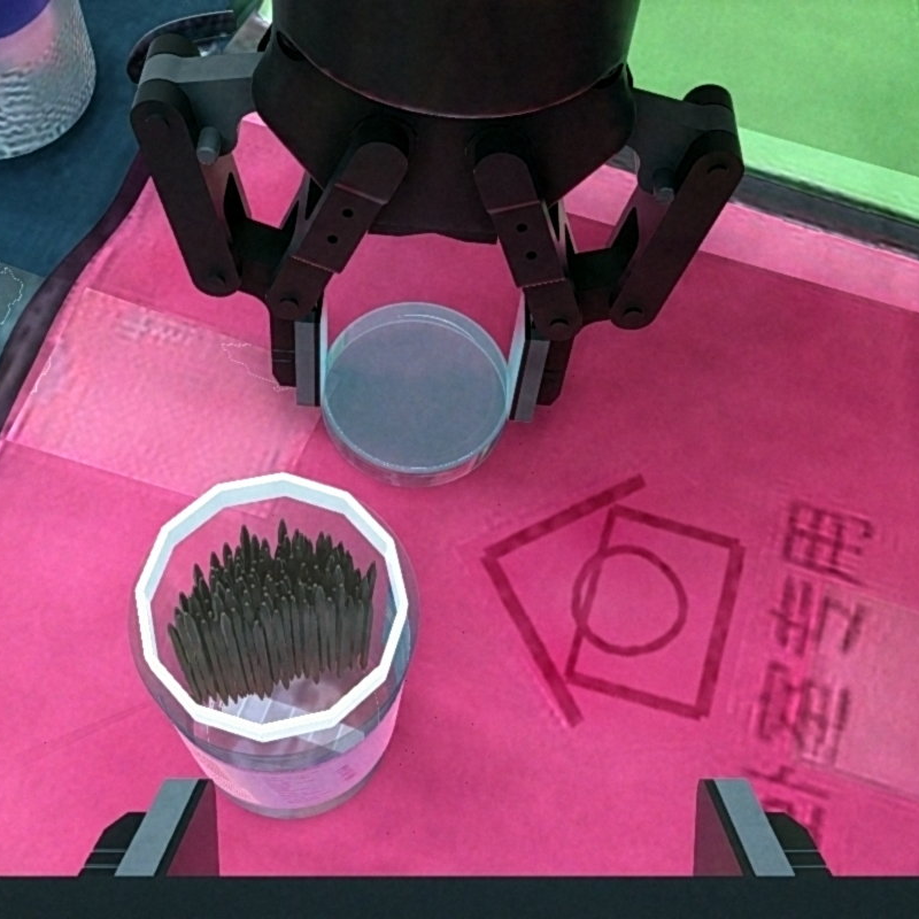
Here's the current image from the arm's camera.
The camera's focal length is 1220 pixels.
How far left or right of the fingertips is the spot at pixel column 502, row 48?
Best guess: 0.8 cm to the right.

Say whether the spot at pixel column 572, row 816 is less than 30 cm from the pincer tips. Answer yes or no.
Yes

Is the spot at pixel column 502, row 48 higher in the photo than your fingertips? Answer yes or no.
Yes.

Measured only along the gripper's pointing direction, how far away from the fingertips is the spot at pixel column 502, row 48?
Roughly 5.8 cm.

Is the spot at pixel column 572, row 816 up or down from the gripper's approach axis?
You'd move down.

